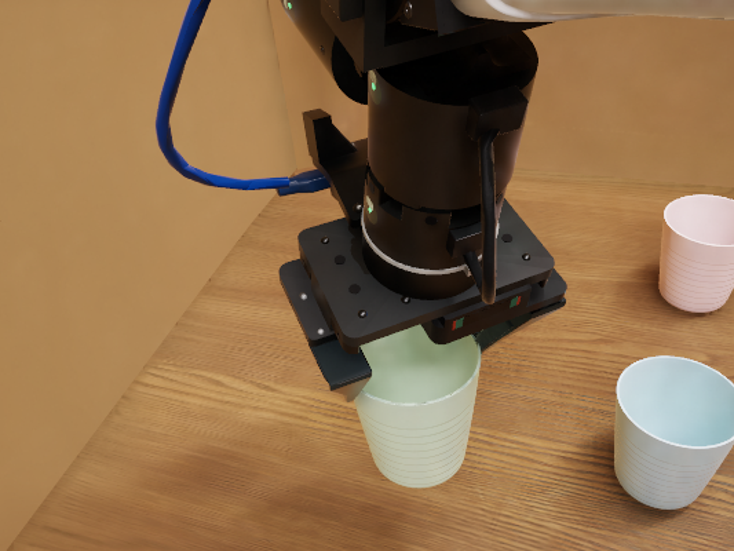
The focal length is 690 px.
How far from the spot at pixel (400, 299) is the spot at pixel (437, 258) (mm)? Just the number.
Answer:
31
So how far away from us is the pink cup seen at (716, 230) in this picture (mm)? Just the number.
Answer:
628
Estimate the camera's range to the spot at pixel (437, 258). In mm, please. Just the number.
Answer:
275
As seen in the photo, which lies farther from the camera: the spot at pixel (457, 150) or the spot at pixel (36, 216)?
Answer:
spot at pixel (36, 216)
